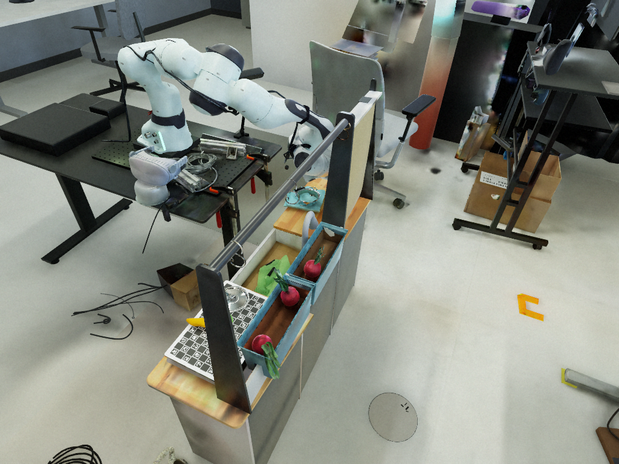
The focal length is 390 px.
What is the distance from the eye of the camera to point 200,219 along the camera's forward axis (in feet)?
4.460

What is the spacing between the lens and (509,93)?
292.4 centimetres

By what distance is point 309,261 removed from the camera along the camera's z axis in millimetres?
1175

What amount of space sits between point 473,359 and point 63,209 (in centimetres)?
249.2

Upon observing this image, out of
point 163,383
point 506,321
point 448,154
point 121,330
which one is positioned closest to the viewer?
point 163,383

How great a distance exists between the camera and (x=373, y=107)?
4.706 feet

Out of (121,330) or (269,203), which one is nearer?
(269,203)

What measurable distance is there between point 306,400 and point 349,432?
205 millimetres

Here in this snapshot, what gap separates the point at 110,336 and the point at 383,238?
153.6 cm

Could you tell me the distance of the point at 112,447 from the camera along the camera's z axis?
144.9cm

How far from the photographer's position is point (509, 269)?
2.213 meters

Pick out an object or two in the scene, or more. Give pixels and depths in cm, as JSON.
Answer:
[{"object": "tall carton", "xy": [476, 130], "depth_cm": 290.8}, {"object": "red radish", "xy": [315, 269], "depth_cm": 116.4}]

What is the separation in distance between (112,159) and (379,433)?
1514mm

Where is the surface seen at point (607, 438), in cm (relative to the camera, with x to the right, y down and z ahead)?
(114.2, 79.4, 151.0)

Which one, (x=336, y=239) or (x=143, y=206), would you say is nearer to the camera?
(x=336, y=239)

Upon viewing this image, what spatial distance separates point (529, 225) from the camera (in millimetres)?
2441

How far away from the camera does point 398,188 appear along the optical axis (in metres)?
2.785

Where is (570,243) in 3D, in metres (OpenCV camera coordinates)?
(1.596, 0.068, 2.404)
